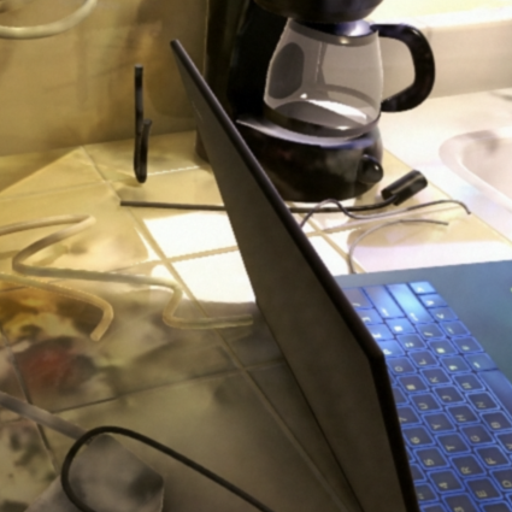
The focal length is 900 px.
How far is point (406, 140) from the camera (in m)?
0.978
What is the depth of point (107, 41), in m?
0.901
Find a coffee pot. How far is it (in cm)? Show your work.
Position in the image: (330, 76)
Edges: (267, 78), (434, 78)
Size in the image = 434 - 267 = 167 px
Physical size ≈ 15.4 cm
Distance from the camera = focal length × physical size / size in the image = 900 × 15.4 / 167 = 83.0 cm
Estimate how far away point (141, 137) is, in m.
0.848
